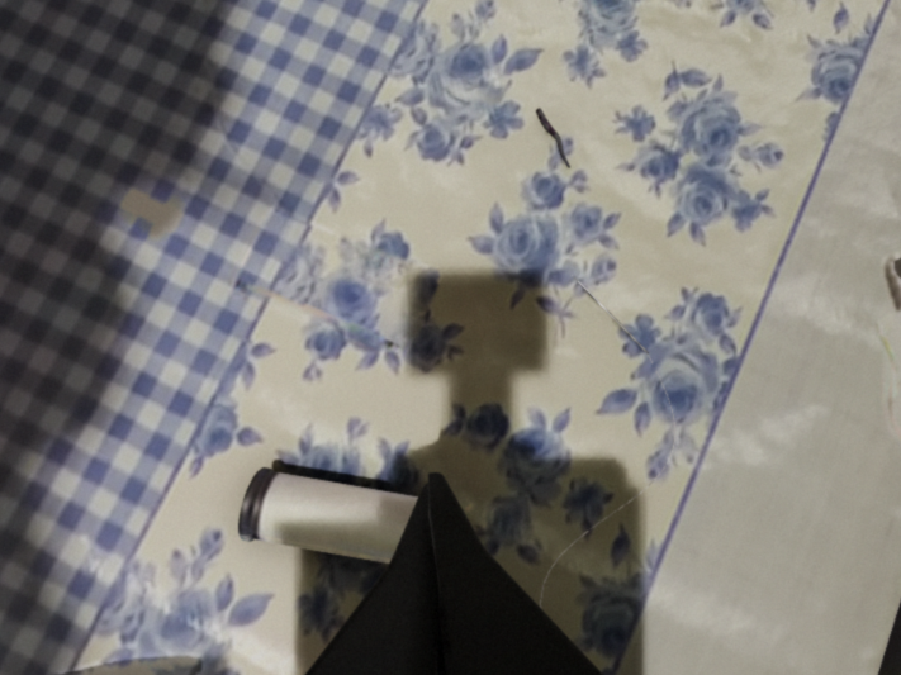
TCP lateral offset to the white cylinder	left 23 millimetres
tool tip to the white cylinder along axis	12 millimetres
